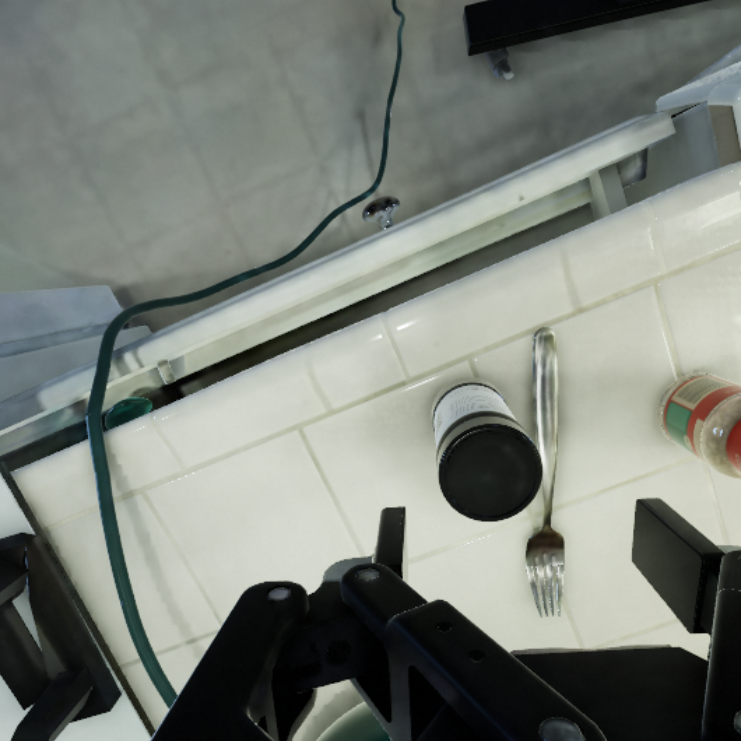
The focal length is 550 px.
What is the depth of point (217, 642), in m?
0.098
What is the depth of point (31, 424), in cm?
43.6
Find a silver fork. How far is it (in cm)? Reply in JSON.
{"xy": [551, 544], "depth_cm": 35.2}
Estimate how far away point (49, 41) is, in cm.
106.1
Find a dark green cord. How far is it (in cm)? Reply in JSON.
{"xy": [294, 252], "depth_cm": 62.1}
